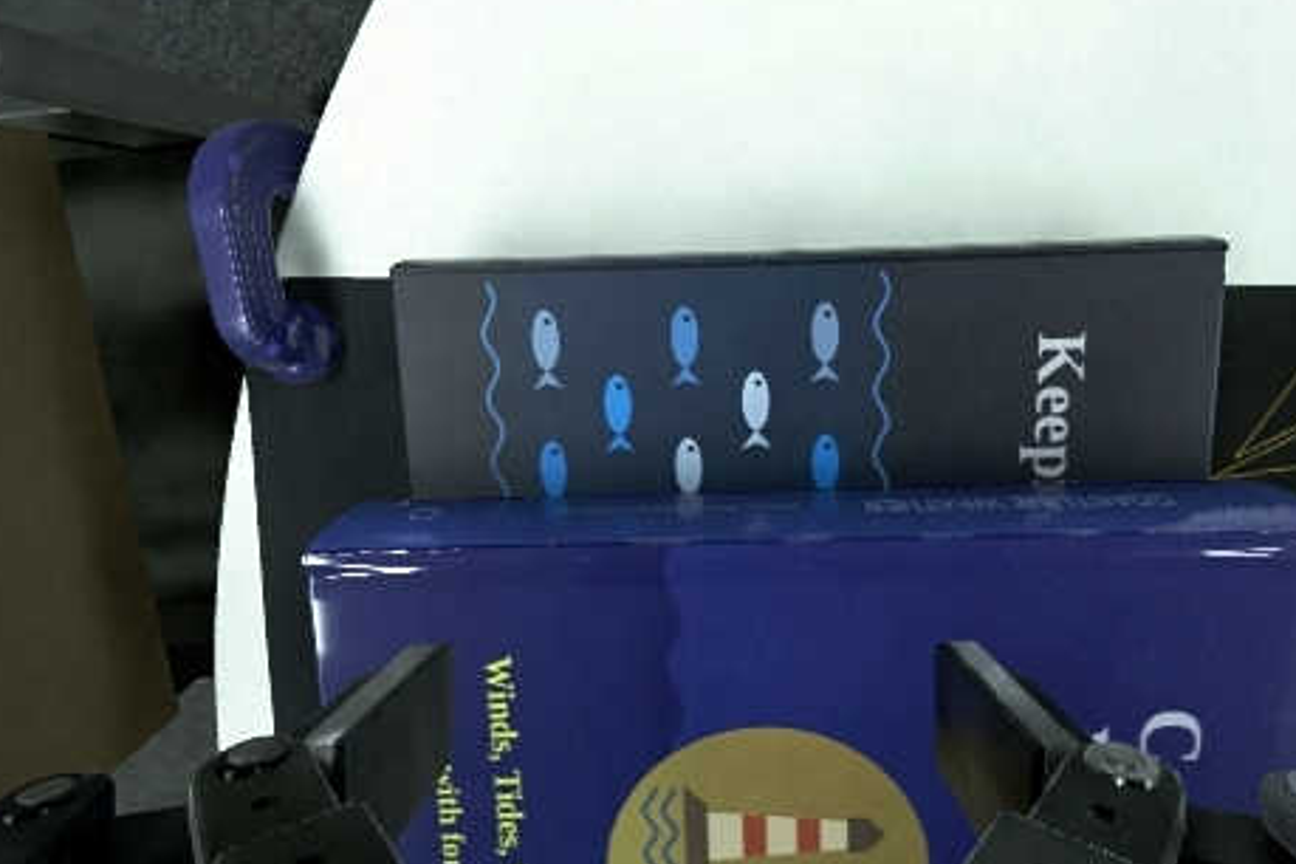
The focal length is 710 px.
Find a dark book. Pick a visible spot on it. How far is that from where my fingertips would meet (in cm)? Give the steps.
Where the fingertips would meet: pixel (694, 668), depth ≈ 13.7 cm
Dark book: pixel (481, 393), depth ≈ 20.6 cm
Ahead = object depth − fingertip depth = 20.6 − 13.7 = 6.9 cm
Right of the fingertips ≈ -6.3 cm
Down from the fingertips ≈ -4.8 cm
Distance = √(ahead² + right² + down²) = √(6.9² + (-6.3)² + (-4.8)²) = 10.5 cm
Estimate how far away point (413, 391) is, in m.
0.206
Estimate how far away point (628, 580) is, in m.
0.177
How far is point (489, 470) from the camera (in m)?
0.210
